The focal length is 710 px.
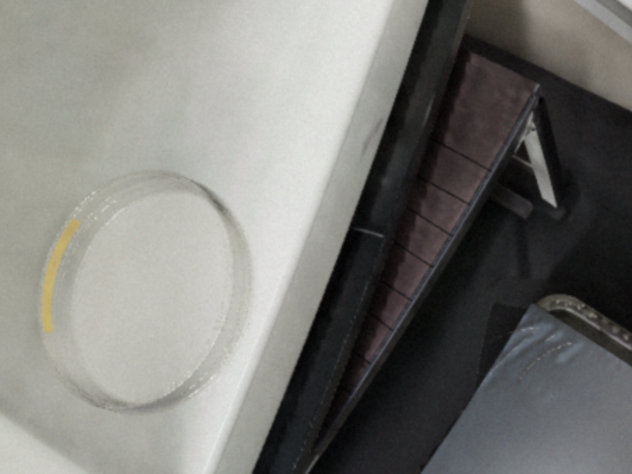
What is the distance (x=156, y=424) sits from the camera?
260mm

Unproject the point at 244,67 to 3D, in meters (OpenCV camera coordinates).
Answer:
(-0.028, -0.070, 0.290)

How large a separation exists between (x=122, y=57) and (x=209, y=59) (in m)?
0.051

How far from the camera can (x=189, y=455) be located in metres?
0.251

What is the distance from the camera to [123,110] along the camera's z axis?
311 mm

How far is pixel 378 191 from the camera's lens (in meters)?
0.311

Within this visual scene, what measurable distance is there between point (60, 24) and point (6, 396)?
19.4 centimetres

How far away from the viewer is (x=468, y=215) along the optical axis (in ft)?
1.043

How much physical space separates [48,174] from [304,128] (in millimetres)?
131

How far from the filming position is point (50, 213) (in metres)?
0.312

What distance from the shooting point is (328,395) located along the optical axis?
288 mm

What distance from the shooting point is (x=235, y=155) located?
0.279m

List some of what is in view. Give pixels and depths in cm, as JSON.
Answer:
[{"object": "petri dish", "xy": [116, 321], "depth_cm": 25.5}]

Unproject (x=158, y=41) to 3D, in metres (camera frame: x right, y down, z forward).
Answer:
(-0.070, -0.091, 0.314)
